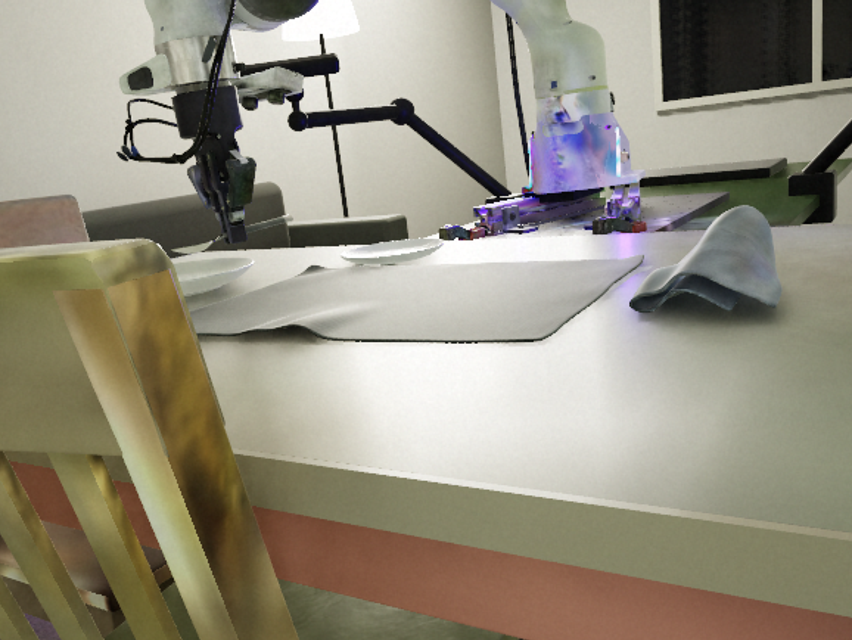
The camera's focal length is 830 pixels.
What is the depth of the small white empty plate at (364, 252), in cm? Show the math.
Physical size ≈ 13.0 cm
Edges: (341, 258), (442, 246)
Apparent size = √((442 - 341)² + (258 - 246)²) = 102 px
Distance from the camera = focal length · physical size / apparent size = 830 · 13.0 / 102 = 105.8 cm
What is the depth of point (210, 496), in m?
0.388
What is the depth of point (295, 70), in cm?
144.9
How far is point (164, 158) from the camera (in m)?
0.920
